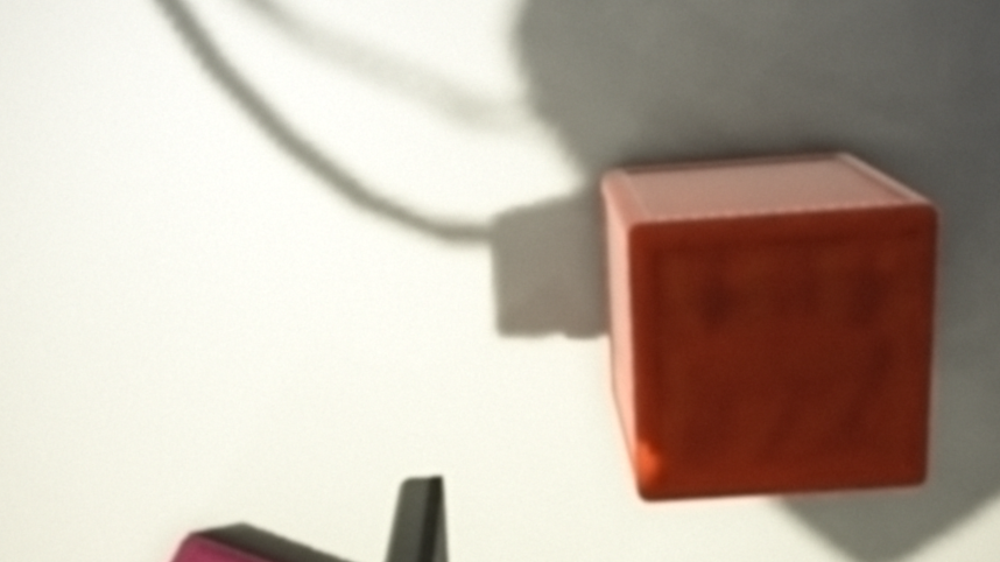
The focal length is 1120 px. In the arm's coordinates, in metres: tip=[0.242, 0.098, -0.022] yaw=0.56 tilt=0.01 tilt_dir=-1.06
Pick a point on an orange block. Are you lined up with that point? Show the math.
Orange block: at (719, 299)
Spot straight below the gripper: (702, 406)
Gap right in the image ≈ 0.003 m
Gap up in the image ≈ 0.020 m
Image right, in the arm's axes = (cos(yaw), sin(yaw)) = (cos(0.56), sin(0.56)) = (0.847, 0.531)
Image up, in the arm's axes = (-sin(yaw), cos(yaw)) = (-0.531, 0.847)
Move = gap right × image right + gap up × image up = 0.003 × (0.847, 0.531) + 0.020 × (-0.531, 0.847) = (-0.008, 0.019) m
Goal = tip + move = (0.242, 0.098) + (-0.008, 0.019) = (0.234, 0.117) m
Distance to move = √((-0.008)² + 0.019²) = 0.021 m
Lined up (within 0.02 m)? 0.021 ≥ 0.02, so no
